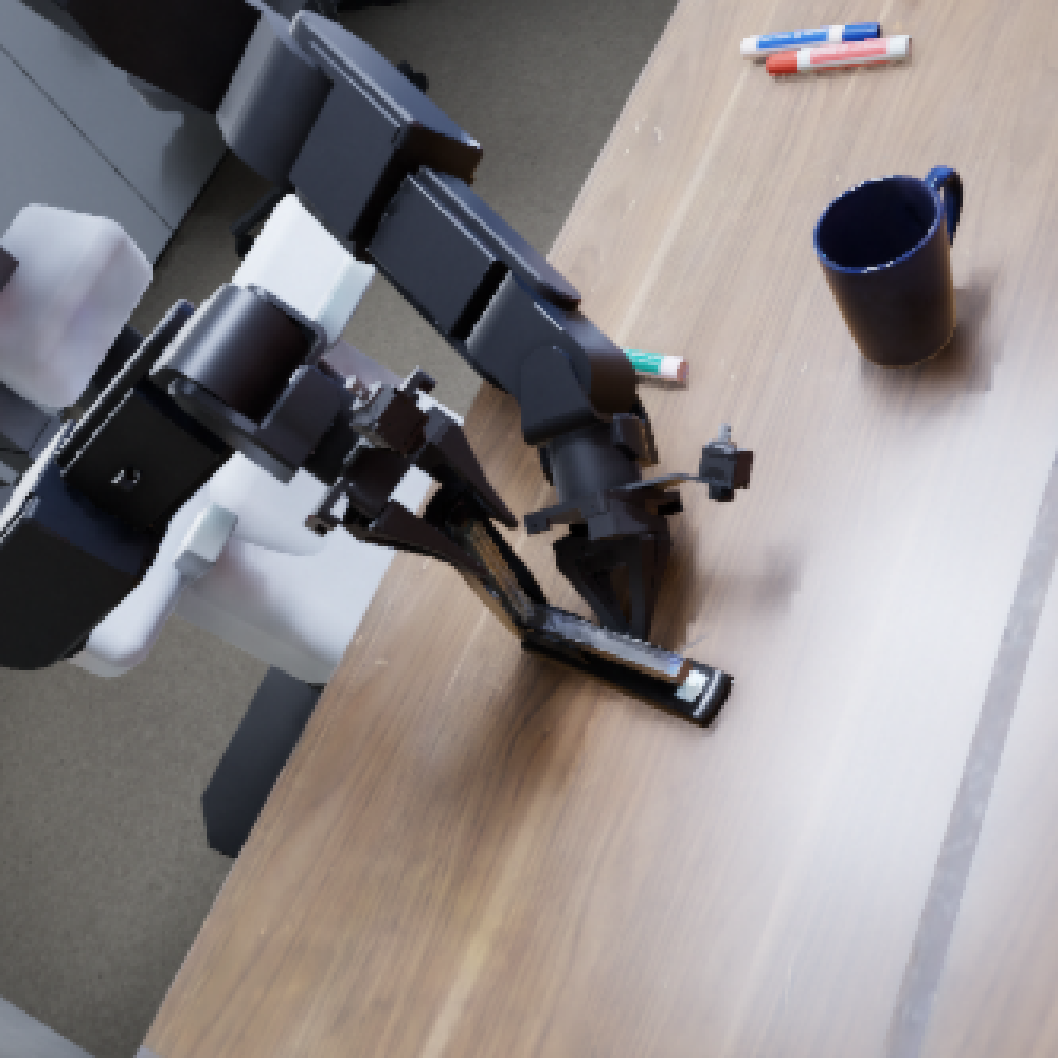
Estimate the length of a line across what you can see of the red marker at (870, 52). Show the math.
Actual span ≈ 9.3 cm
Opposite edges: (798, 61), (911, 47)
Span in the image = √((911 − 798)² + (61 − 47)²) = 114 px
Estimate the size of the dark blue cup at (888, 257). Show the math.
Actual span ≈ 12.1 cm
Opposite edges: (888, 175), (888, 367)
Span in the image = 367 − 175 = 192 px
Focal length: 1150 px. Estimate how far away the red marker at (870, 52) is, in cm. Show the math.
Distance = focal length × actual span / span in the image = 1150 × 9.3 / 114 = 93.8 cm
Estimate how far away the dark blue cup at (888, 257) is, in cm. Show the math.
Distance = focal length × actual span / span in the image = 1150 × 12.1 / 192 = 72.5 cm
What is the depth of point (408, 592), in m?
0.881
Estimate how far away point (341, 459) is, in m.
0.629
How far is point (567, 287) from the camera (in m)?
0.756
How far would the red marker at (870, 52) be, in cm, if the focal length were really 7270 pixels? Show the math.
Distance = focal length × actual span / span in the image = 7270 × 9.3 / 114 = 593.1 cm
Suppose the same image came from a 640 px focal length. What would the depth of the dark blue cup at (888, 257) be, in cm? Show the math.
Distance = focal length × actual span / span in the image = 640 × 12.1 / 192 = 40.3 cm
